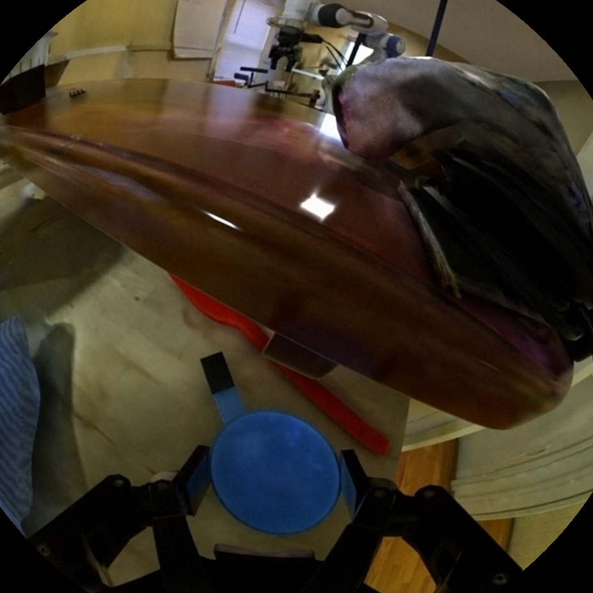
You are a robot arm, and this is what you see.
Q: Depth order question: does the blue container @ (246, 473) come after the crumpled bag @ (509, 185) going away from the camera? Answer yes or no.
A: yes
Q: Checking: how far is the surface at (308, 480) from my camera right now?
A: approx. 12.4 cm
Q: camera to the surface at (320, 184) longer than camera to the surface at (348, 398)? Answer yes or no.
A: no
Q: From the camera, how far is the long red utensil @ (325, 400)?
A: approx. 18.5 cm
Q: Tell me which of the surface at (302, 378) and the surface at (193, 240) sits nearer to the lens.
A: the surface at (193, 240)
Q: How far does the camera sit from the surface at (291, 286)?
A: approx. 6.8 cm
